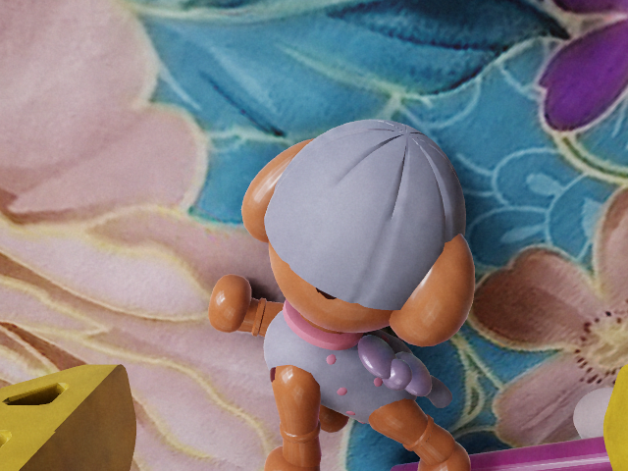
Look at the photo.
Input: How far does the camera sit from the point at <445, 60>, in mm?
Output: Approx. 126 mm.
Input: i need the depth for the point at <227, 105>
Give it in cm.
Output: Approx. 13.4 cm.
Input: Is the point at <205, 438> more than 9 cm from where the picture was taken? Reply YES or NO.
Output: YES.
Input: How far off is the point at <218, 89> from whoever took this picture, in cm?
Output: Approx. 13.2 cm.
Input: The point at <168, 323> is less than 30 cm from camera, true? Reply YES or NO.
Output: YES.
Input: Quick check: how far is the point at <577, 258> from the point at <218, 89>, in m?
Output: Approx. 0.090 m.
